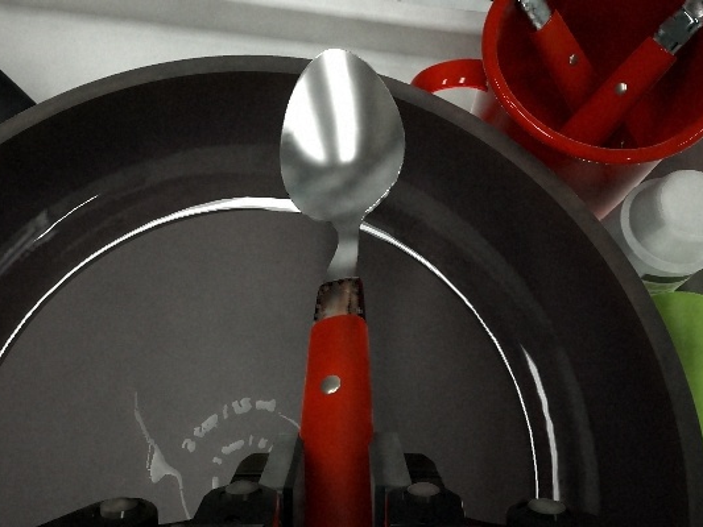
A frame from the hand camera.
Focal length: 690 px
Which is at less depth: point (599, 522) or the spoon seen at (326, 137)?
Point (599, 522).
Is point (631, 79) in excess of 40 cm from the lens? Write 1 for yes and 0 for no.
0
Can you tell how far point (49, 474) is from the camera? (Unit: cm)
27.2 cm.
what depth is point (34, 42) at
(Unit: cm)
34.5 cm.
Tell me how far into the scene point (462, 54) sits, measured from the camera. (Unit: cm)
33.3 cm.
